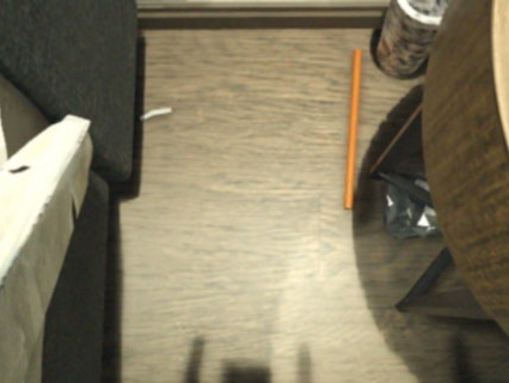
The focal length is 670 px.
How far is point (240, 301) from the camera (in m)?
0.86
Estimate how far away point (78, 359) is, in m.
0.66
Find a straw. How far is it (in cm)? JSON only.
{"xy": [356, 53], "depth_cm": 90.6}
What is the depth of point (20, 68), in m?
0.43
